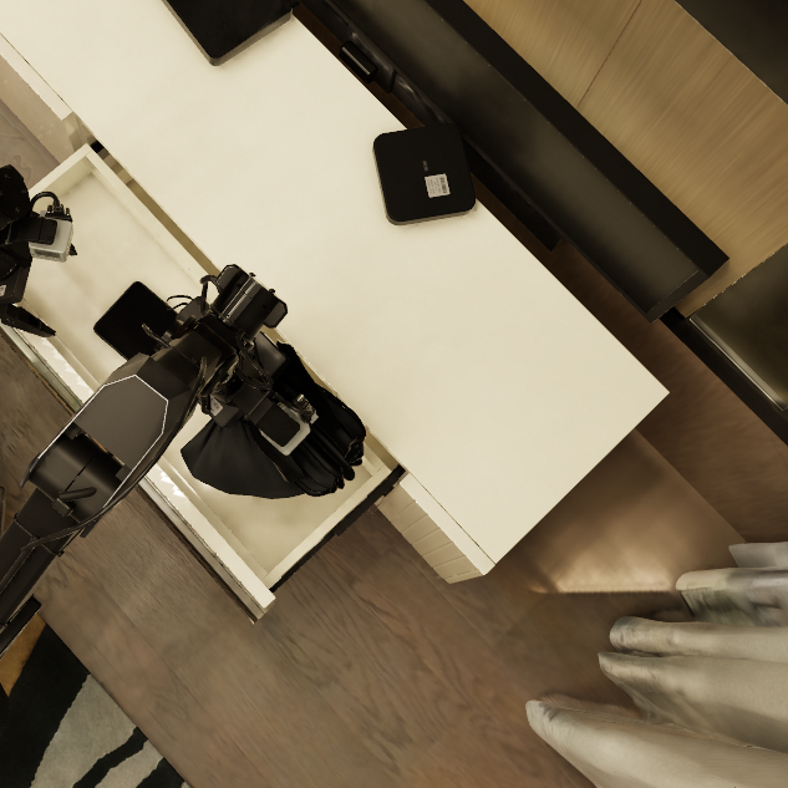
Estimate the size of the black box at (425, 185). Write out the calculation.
Physical size ≈ 11.6 cm
Endpoints: (414, 128), (433, 220)
Size in the image = √((433 − 414)² + (220 − 128)²) = 94 px
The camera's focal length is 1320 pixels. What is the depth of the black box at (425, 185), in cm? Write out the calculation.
Depth = focal length × physical size ÷ size in the image = 1320 × 11.6 ÷ 94 = 162.9 cm
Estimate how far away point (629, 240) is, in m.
1.460
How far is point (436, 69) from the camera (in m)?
1.552
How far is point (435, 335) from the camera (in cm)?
155.4
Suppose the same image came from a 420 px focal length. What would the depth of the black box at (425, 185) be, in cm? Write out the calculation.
Depth = focal length × physical size ÷ size in the image = 420 × 11.6 ÷ 94 = 51.8 cm
